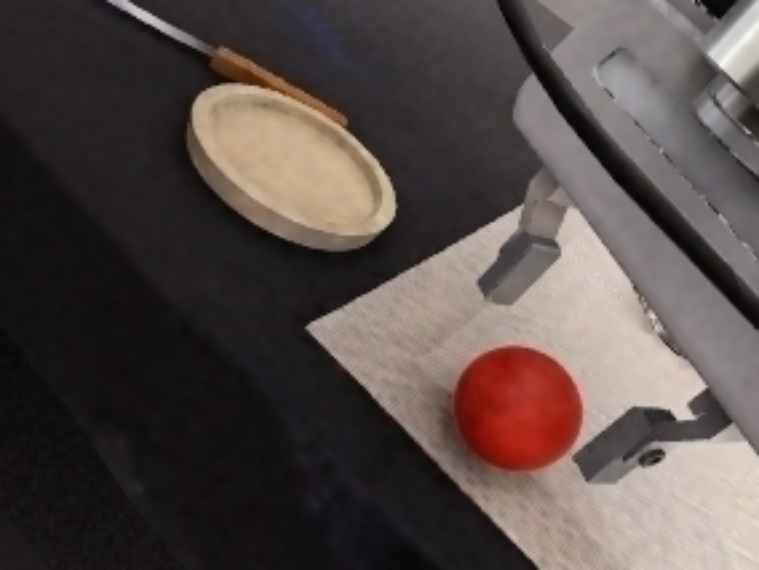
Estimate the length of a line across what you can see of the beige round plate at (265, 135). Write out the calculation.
Actual span ≈ 12.3 cm
Edges: (192, 104), (381, 230)
Span in the image = √((381 − 192)² + (230 − 104)²) = 227 px
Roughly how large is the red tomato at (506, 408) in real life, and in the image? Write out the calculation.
Actual span ≈ 5.3 cm
Edges: (452, 408), (581, 408)
Span in the image = 581 − 452 = 129 px
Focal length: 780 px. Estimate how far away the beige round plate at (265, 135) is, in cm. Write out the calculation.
Distance = focal length × actual span ÷ span in the image = 780 × 12.3 ÷ 227 = 42.3 cm
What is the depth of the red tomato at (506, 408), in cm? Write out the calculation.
Distance = focal length × actual span ÷ span in the image = 780 × 5.3 ÷ 129 = 32.0 cm
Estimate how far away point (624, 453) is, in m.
0.28
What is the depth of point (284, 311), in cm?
35.6
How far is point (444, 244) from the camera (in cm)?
47.5
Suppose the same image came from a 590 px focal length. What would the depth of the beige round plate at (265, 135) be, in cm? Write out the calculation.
Distance = focal length × actual span ÷ span in the image = 590 × 12.3 ÷ 227 = 32.0 cm
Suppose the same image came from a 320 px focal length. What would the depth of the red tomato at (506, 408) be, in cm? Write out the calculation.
Distance = focal length × actual span ÷ span in the image = 320 × 5.3 ÷ 129 = 13.1 cm
